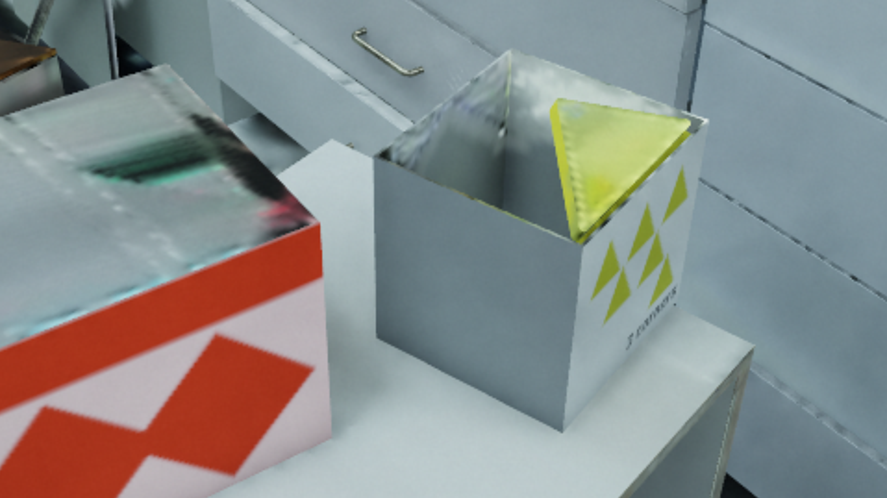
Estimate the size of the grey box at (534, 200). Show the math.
Actual size ≈ 16.6 cm
Endpoints: (467, 384), (581, 74)
Size in pixels = √((581 - 467)² + (384 - 74)²) = 330 px
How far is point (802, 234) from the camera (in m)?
1.069
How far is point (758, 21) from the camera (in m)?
1.016
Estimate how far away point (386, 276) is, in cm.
66.1
